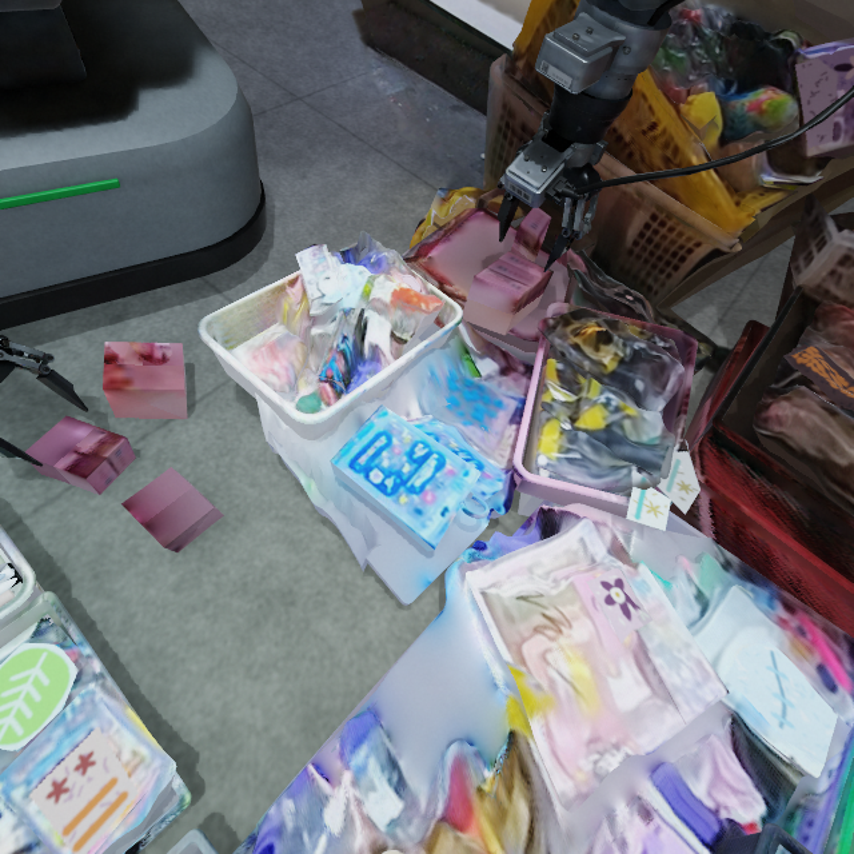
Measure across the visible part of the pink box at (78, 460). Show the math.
Actual size ≈ 7.6 cm
Opposite edges: (70, 484), (91, 424)
Size in pixels = √((91 − 70)² + (484 − 424)²) = 64 px
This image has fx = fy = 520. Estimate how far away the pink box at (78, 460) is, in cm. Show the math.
Distance from the camera = focal length × actual size ÷ size in pixels = 520 × 7.6 ÷ 64 = 61.8 cm
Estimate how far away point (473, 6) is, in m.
1.216
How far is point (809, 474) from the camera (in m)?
0.566
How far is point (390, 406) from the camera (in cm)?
63.4
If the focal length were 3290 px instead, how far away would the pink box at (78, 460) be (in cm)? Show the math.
Distance from the camera = focal length × actual size ÷ size in pixels = 3290 × 7.6 ÷ 64 = 390.7 cm
